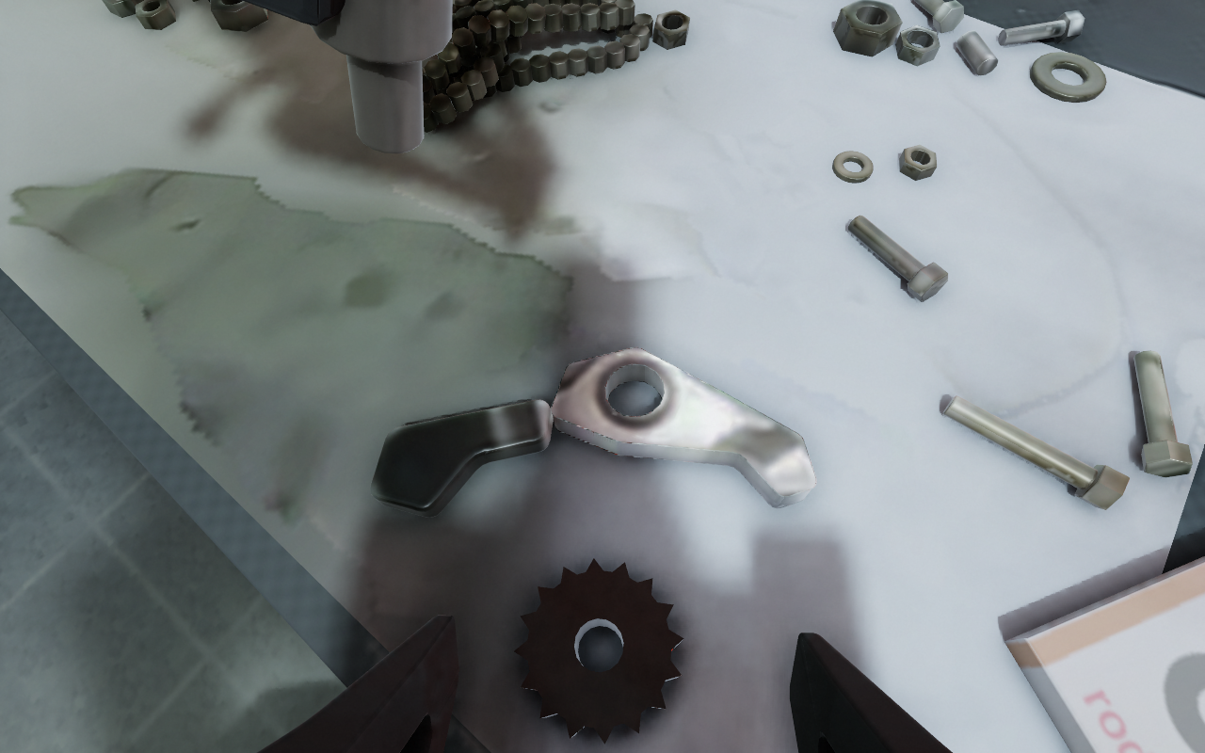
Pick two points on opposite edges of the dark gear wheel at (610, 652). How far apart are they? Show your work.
Actual span ~ 2.7 cm
Edges: (527, 639), (673, 662)
Span in pixels = sqrt((673 - 527)**2 + (662 - 639)**2) = 148 px
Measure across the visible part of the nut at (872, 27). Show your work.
Actual span ~ 2.1 cm
Edges: (837, 20), (897, 33)
Span in pixels = sqrt((897 - 837)**2 + (33 - 20)**2) = 61 px
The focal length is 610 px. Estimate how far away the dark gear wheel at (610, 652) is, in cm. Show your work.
Depth = focal length * actual span / span in pixels = 610 * 2.7 / 148 = 11.1 cm
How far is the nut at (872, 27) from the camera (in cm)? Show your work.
Depth = focal length * actual span / span in pixels = 610 * 2.1 / 61 = 21.0 cm
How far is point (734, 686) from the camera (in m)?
0.122
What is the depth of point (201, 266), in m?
0.175
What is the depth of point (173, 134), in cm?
20.2
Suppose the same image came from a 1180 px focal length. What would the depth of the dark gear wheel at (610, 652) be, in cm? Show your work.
Depth = focal length * actual span / span in pixels = 1180 * 2.7 / 148 = 21.5 cm
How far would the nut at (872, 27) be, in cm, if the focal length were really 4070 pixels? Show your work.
Depth = focal length * actual span / span in pixels = 4070 * 2.1 / 61 = 140.1 cm
